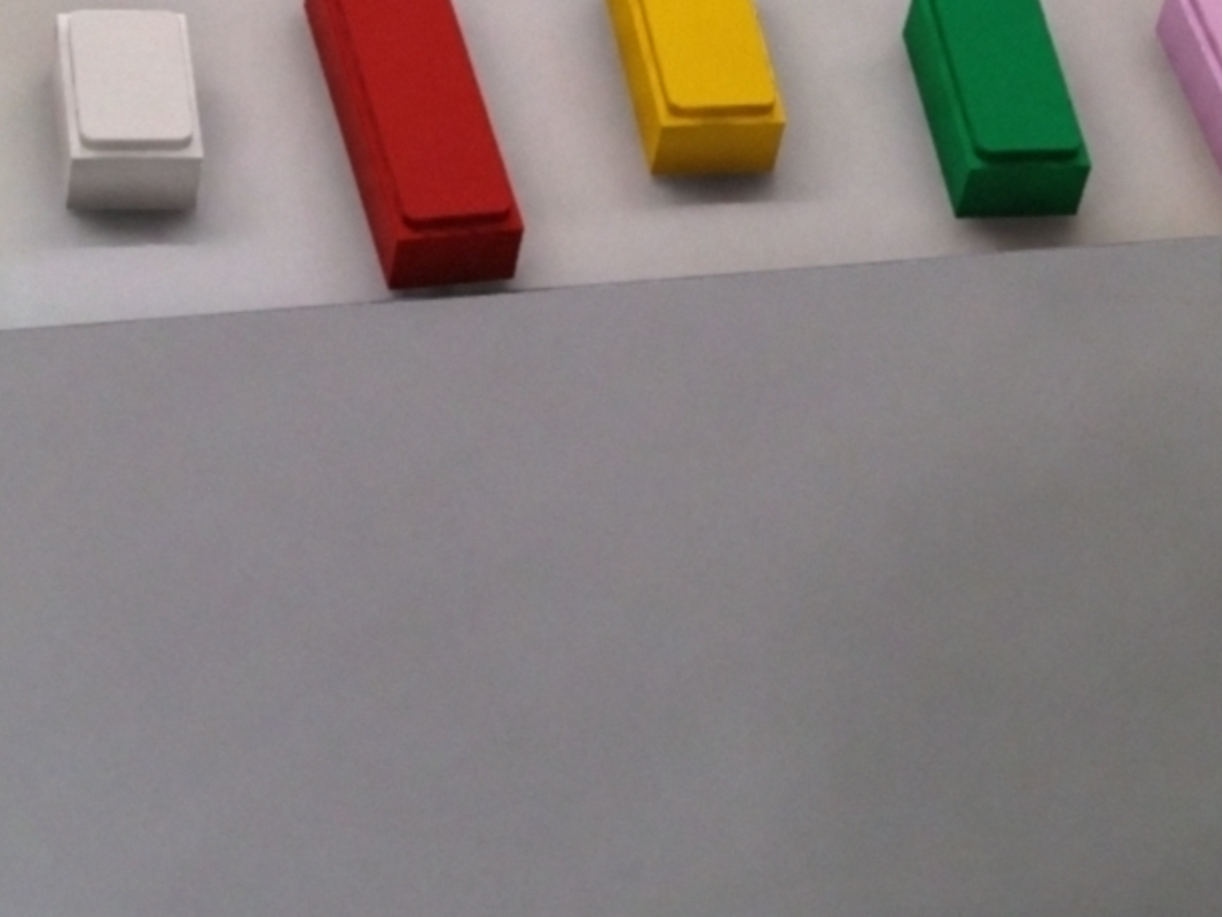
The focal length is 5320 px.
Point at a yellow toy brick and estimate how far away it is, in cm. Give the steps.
Location: (686, 9)
Edge pixels: (625, 73), (763, 39)
Apparent size = √((763 - 625)² + (73 - 39)²) = 142 px
Real size ≈ 1.8 cm
Depth = focal length · real size / apparent size = 5320 · 1.8 / 142 = 67.4 cm
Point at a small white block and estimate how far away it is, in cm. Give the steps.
Location: (121, 111)
Edge pixels: (116, 10), (136, 208)
Apparent size = √((136 - 116)² + (208 - 10)²) = 199 px
Real size ≈ 2.5 cm
Depth = focal length · real size / apparent size = 5320 · 2.5 / 199 = 66.8 cm
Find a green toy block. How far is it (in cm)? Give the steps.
Location: (1024, 161)
Edge pixels: (926, 119), (1065, 79)
Apparent size = √((1065 - 926)² + (119 - 79)²) = 145 px
Real size ≈ 1.8 cm
Depth = focal length · real size / apparent size = 5320 · 1.8 / 145 = 66.0 cm
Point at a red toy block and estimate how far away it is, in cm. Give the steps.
Location: (356, 7)
Edge pixels: (341, 137), (481, 95)
Apparent size = √((481 - 341)² + (137 - 95)²) = 146 px
Real size ≈ 1.9 cm
Depth = focal length · real size / apparent size = 5320 · 1.9 / 146 = 69.2 cm
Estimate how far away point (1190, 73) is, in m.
0.679
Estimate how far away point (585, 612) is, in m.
0.607
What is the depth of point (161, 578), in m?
0.602
